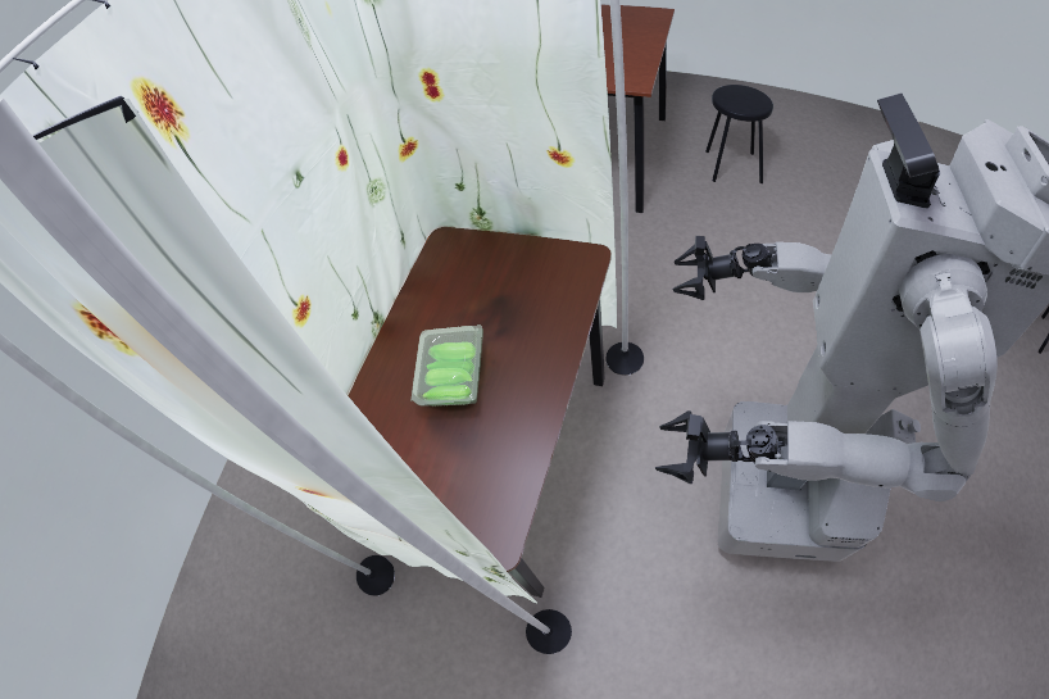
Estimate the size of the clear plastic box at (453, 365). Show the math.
Real span: about 16.5 cm
Edges: (415, 362), (479, 368)
Span in the image = sqrt((479 - 415)^2 + (368 - 362)^2) = 64 px
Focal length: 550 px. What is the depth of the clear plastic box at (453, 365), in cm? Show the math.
Distance = focal length * real span / span in the image = 550 * 16.5 / 64 = 141.8 cm
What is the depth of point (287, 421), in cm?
34.0
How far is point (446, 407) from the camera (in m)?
1.427
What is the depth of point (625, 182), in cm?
144.5
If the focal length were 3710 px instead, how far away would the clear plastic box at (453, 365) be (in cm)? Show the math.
Distance = focal length * real span / span in the image = 3710 * 16.5 / 64 = 956.5 cm
